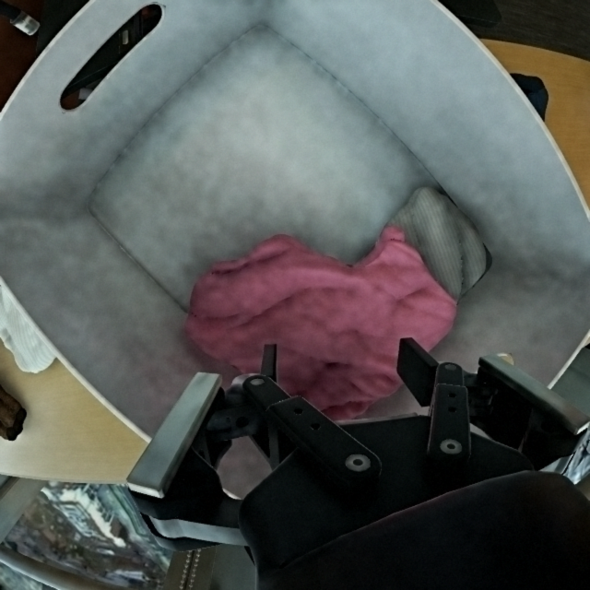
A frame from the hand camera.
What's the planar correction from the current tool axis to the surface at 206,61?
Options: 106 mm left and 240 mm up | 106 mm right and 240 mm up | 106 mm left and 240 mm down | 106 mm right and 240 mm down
106 mm left and 240 mm up
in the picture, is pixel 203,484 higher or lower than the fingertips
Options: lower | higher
lower
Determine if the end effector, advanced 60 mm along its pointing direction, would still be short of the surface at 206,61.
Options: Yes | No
Yes
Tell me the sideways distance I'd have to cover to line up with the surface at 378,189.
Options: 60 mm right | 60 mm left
60 mm right
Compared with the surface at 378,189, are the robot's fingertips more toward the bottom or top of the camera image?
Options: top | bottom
bottom
